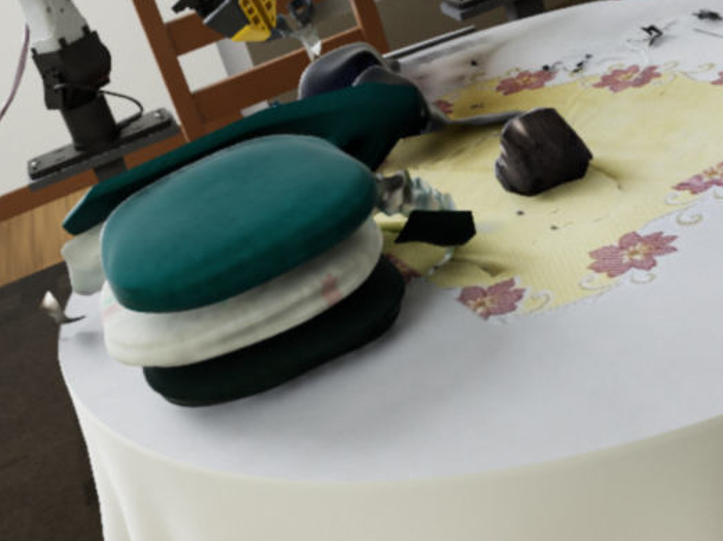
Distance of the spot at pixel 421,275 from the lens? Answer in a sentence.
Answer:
The spot at pixel 421,275 appears at a camera distance of 40.4 inches.
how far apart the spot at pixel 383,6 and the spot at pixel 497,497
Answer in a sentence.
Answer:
The distance of the spot at pixel 383,6 from the spot at pixel 497,497 is about 98.5 inches.
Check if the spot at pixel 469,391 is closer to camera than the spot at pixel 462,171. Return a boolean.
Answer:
true
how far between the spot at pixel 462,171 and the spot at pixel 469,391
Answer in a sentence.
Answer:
The distance of the spot at pixel 462,171 from the spot at pixel 469,391 is about 15.4 inches.
